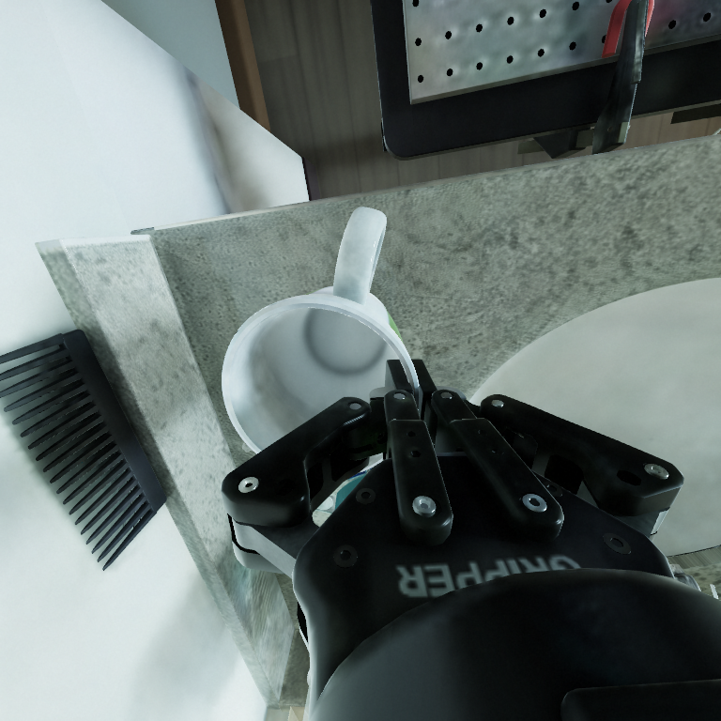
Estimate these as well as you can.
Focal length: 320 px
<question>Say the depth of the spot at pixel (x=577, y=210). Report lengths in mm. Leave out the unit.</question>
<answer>234</answer>
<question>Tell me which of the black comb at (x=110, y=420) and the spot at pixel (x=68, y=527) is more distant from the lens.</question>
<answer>black comb at (x=110, y=420)</answer>
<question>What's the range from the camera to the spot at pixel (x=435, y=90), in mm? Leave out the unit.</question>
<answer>287</answer>
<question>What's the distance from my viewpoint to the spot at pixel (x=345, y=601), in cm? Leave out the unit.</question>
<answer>6.1</answer>
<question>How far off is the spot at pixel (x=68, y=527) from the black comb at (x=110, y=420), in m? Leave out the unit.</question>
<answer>0.066</answer>
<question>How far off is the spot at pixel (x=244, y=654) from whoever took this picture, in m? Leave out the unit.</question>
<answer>0.357</answer>
